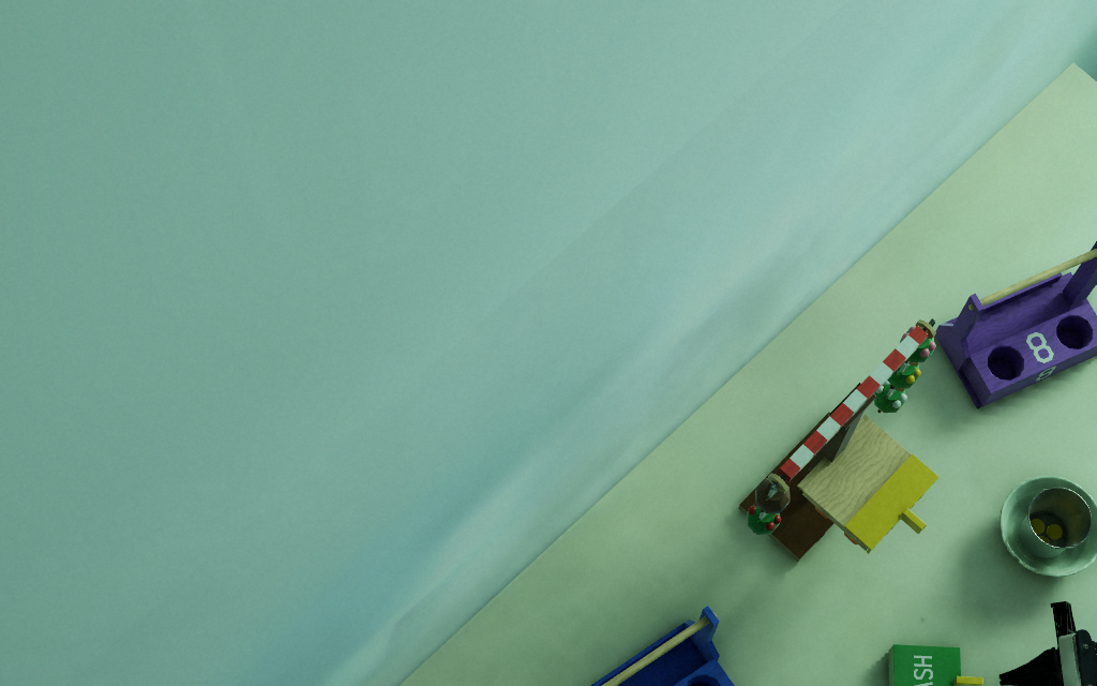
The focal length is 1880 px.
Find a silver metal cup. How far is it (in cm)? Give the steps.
Position in the image: (1063, 513)
Opposite edges: (1020, 537), (1087, 504)
Size in pixels = sqrt((1087 - 1020)^2 + (537 - 504)^2) = 75 px
True size: about 9.7 cm
Depth = focal length * true size / size in pixels = 1880 * 9.7 / 75 = 243.1 cm
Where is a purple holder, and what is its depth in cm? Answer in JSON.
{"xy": [993, 336], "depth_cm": 243.4}
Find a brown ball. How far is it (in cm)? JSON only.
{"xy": [779, 494], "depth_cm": 206.4}
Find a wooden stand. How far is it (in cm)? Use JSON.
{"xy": [829, 474], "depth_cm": 220.7}
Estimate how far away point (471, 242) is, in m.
1.33
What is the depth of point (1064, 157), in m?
2.54
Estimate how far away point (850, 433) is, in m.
2.14
